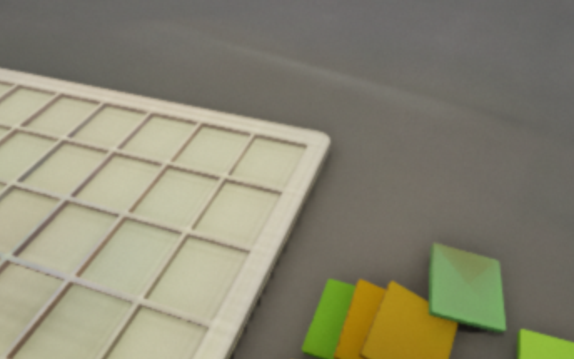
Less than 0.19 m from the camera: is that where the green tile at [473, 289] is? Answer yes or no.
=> yes
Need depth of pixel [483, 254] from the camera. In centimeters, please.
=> 13.3 cm
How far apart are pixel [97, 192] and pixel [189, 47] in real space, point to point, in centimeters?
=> 12.5 cm
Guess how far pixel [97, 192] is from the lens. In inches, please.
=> 7.2 in
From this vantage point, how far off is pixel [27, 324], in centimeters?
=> 14.3 cm
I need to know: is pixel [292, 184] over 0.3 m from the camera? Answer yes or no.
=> no
